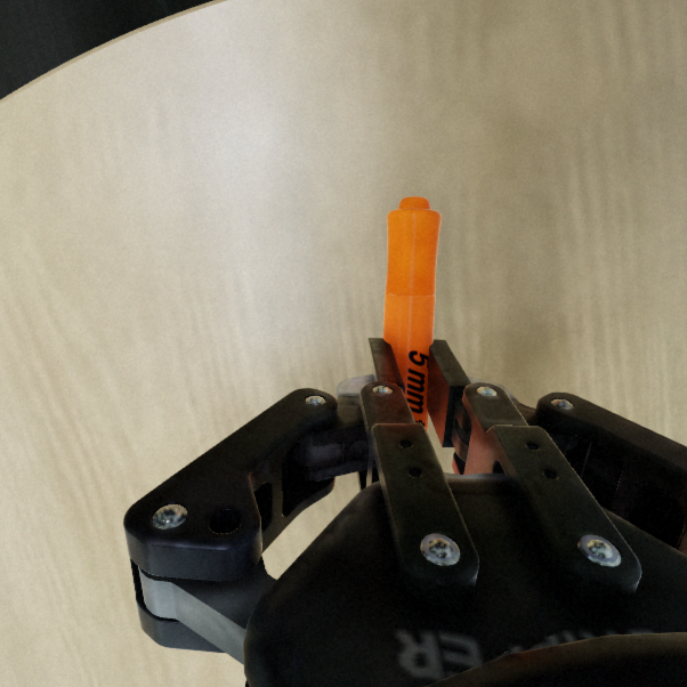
### how far away is the spot at 39,389 from the camera in this shot
I need it in cm. No need to be exact. Tell me briefly.
Estimated at 22 cm.

### Would you say the spot at 177,607 or the spot at 27,498 is farther from the camera? Tell me briefly.
the spot at 27,498

### how much further is the spot at 672,153 than the spot at 345,606 from the cam
I need it in cm. No need to be exact. Tell me briefly.
Just about 15 cm.

### Checking: how far is the spot at 110,284 from my camera right now in cm? No need to be exact. Tell me briefly.
It's roughly 21 cm from the lens.

### depth from camera for the spot at 97,350
I need it in cm. No need to be exact. Tell me briefly.
The depth is 22 cm.

### Could you work out the distance between the spot at 27,498 and the spot at 39,389 in cm? No need to be exact. Tell me briefly.
Just about 6 cm.

